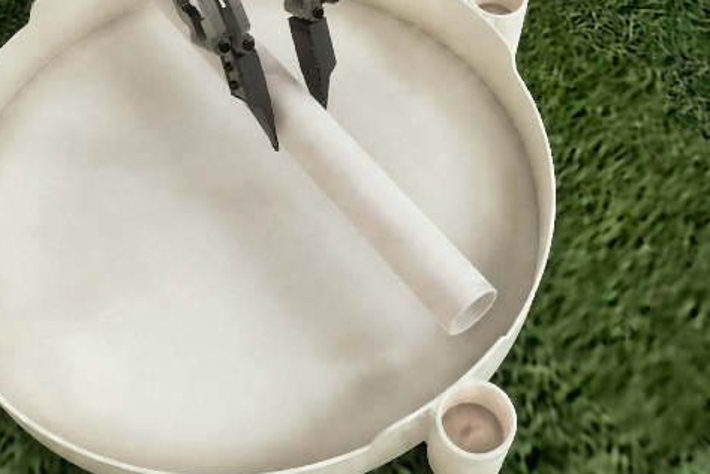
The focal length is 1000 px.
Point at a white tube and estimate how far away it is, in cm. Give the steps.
Location: (318, 141)
Endpoints: (332, 203), (375, 164)
Apparent span = sqrt((375 - 332)^2 + (203 - 164)^2) = 58 px
Actual span ≈ 2.9 cm
Distance = focal length * actual span / apparent span = 1000 * 2.9 / 58 = 50.0 cm
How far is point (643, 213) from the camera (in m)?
0.543
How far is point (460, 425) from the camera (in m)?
0.446
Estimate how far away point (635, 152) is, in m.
0.566
